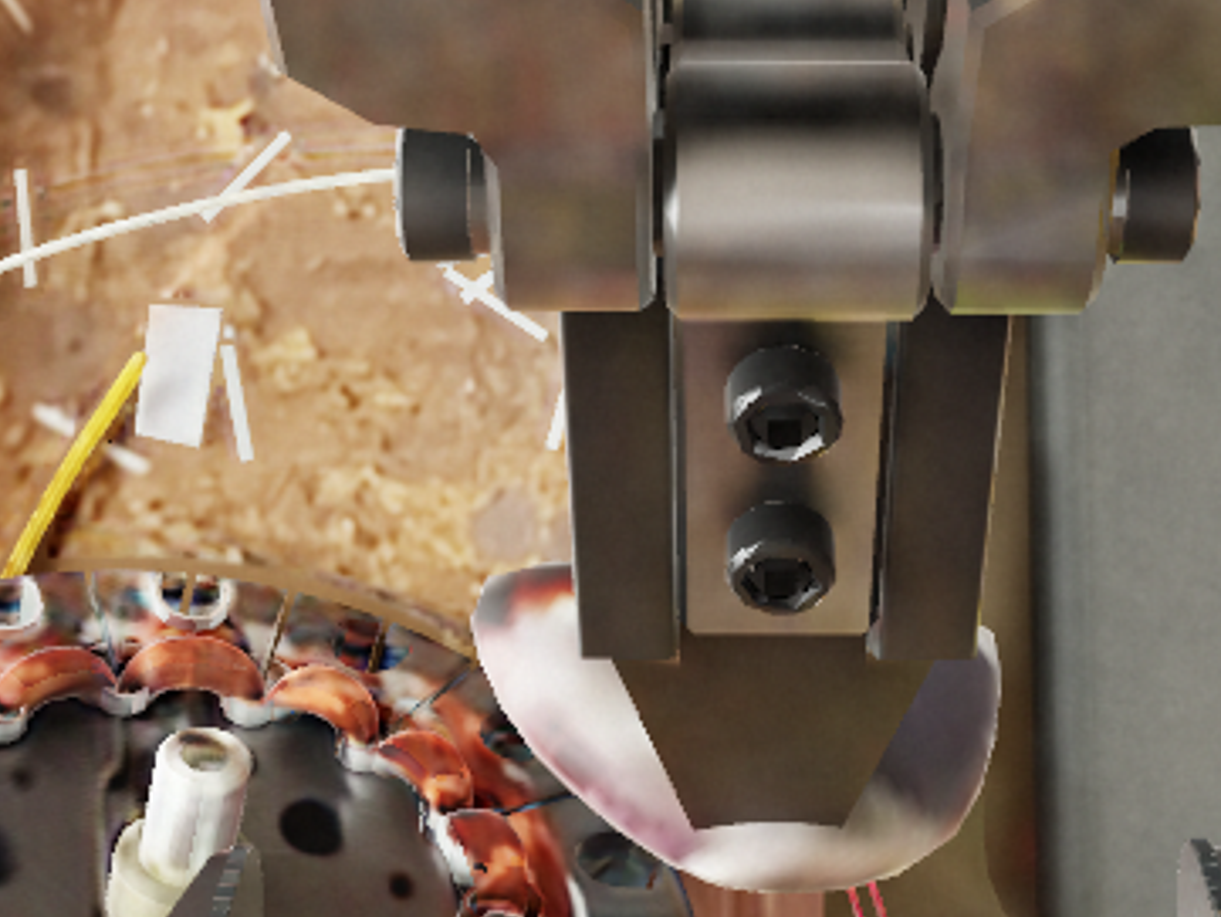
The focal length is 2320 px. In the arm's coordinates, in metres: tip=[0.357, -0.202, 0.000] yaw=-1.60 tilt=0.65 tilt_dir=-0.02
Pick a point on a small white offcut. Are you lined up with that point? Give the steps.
Small white offcut: pixel (177, 360)
Spot straight below the gripper: (720, 852)
Gap right in the image ~ -0.083 m
Gap up in the image ~ 0.044 m
Image right, in the arm's axes = (cos(yaw), sin(yaw)) = (cos(-1.60), sin(-1.60)) = (-0.029, -1.000)
Image up, in the arm's axes = (-sin(yaw), cos(yaw)) = (1.000, -0.029)
Move = gap right * image right + gap up * image up = -0.083 * (-0.029, -1.000) + 0.044 * (1.000, -0.029) = (0.046, 0.082) m
New position = tip + move = (0.357, -0.202) + (0.046, 0.082) = (0.403, -0.120) m
Distance to move = sqrt(0.046**2 + 0.082**2) = 0.094 m
Lined up (within 0.02 m)? 0.094 >= 0.02, so no
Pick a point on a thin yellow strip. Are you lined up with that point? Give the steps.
Thin yellow strip: pixel (72, 461)
Spot straight below the gripper: (720, 852)
Gap right in the image ~ -0.098 m
Gap up in the image ~ 0.028 m
Image right, in the arm's axes = (cos(yaw), sin(yaw)) = (cos(-1.60), sin(-1.60)) = (-0.029, -1.000)
Image up, in the arm's axes = (-sin(yaw), cos(yaw)) = (1.000, -0.029)
Move = gap right * image right + gap up * image up = -0.098 * (-0.029, -1.000) + 0.028 * (1.000, -0.029) = (0.031, 0.097) m
New position = tip + move = (0.357, -0.202) + (0.031, 0.097) = (0.388, -0.105) m
Distance to move = sqrt(0.031**2 + 0.097**2) = 0.102 m
Lined up (within 0.02 m)? 0.102 >= 0.02, so no
